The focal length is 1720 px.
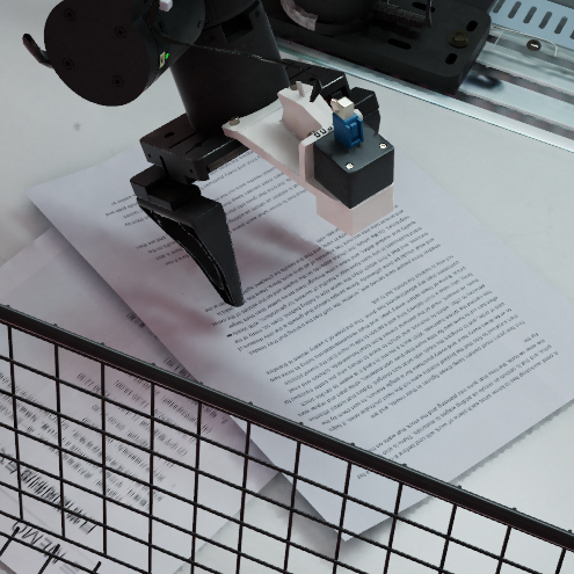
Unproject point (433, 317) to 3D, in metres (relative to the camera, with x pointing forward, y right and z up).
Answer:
(0.968, 0.082, -0.017)

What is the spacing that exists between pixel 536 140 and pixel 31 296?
1.076ft

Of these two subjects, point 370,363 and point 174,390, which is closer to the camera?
point 174,390

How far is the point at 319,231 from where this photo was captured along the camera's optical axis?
3.302 feet

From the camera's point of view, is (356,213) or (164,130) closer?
(356,213)

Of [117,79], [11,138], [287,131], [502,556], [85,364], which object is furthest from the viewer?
[11,138]

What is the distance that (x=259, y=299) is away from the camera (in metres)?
0.972

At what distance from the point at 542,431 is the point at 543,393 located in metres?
0.023

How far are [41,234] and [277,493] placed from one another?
224 mm

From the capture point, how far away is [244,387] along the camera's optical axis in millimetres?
923

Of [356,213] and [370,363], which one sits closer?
[356,213]

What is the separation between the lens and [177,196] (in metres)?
0.897

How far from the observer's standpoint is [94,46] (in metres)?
0.807

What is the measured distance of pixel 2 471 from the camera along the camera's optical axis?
0.894 meters

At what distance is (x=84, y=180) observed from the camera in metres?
1.021

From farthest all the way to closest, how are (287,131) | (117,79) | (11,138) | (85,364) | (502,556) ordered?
(11,138) > (85,364) > (287,131) > (117,79) > (502,556)

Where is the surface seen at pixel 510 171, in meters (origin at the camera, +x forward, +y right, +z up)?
(1.050, 0.136, 0.071)

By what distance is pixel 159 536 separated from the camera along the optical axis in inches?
34.34

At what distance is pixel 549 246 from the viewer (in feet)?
3.318

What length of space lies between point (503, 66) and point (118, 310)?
12.56 inches

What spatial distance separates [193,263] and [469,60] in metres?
0.243

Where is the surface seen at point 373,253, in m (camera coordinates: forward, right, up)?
(0.997, 0.050, 0.019)

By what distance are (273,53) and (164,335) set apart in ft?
0.545
